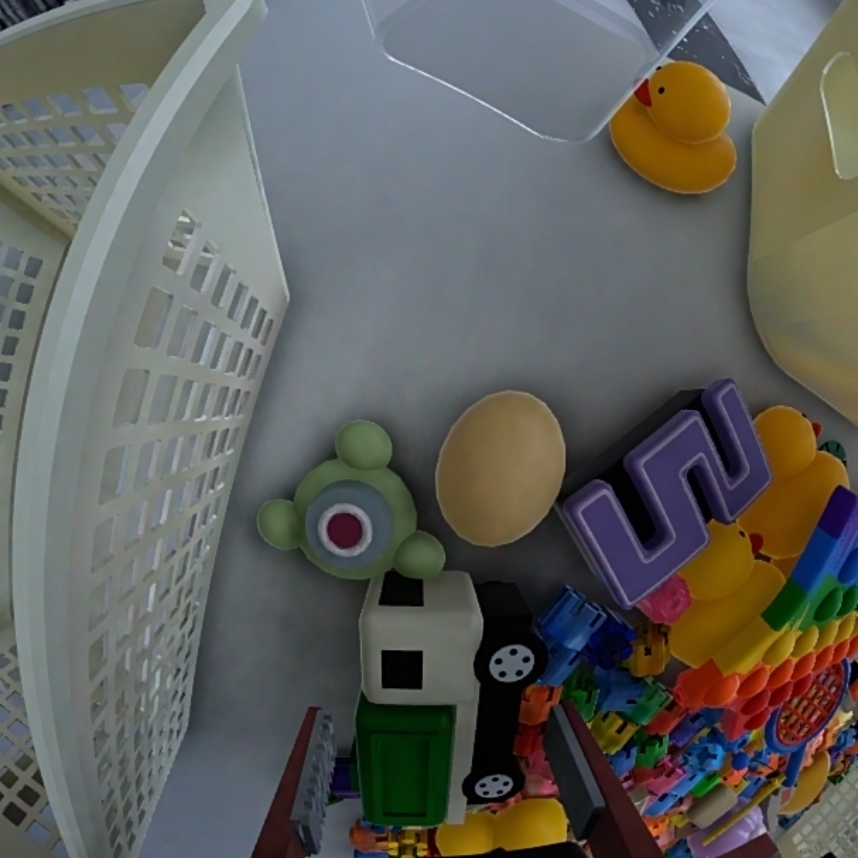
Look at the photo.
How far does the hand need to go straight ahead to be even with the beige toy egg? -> 0.6 cm more.
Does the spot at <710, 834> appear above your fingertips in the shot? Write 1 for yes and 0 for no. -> 0.
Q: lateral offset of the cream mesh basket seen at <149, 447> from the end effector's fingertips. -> 10.4 cm left or so.
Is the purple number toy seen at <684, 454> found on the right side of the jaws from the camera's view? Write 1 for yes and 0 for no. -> 1
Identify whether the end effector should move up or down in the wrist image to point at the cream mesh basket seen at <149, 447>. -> Up, in the image.
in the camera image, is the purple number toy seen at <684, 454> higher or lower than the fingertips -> In the camera image, the purple number toy seen at <684, 454> appears higher than the fingertips.
